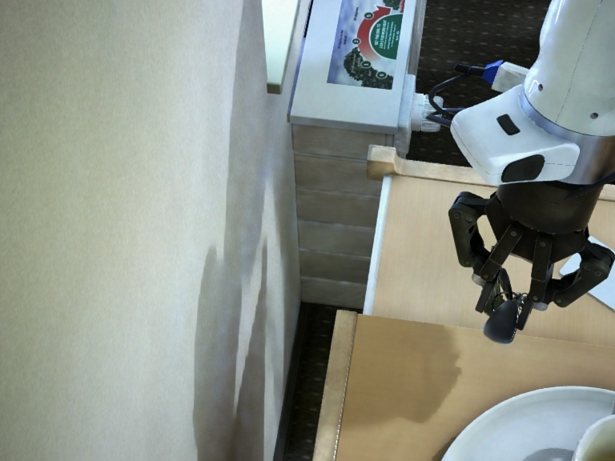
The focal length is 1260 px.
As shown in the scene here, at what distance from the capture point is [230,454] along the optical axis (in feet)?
4.21

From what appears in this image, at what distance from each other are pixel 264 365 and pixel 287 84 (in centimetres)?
33.7

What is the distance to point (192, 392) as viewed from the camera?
1015 mm

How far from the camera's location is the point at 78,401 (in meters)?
0.67

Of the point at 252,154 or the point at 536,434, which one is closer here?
the point at 536,434

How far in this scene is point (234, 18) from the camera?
39.43 inches

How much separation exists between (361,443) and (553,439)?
0.16 meters

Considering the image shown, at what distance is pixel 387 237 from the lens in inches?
48.19

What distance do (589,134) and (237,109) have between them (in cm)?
32.3

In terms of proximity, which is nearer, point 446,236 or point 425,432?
point 425,432

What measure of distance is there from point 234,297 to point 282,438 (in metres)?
0.64

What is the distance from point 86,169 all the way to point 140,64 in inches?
4.20

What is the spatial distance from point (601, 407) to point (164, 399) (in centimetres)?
39.5

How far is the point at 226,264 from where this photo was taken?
1.11 m

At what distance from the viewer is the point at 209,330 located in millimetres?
1061

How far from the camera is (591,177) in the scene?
35.67 inches

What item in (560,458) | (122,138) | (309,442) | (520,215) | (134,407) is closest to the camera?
(122,138)

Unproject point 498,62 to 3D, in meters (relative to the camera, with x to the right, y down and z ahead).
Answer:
(0.156, -0.137, 1.022)

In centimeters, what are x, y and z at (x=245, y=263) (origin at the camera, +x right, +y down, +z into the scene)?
(-6.1, 3.2, 122.8)

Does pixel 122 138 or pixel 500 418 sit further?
pixel 500 418

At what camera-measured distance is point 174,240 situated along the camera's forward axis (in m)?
0.87

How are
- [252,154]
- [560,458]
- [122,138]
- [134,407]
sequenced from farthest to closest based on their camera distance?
[252,154], [560,458], [134,407], [122,138]

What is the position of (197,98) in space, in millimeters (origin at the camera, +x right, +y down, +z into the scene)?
(-78, -93, 891)
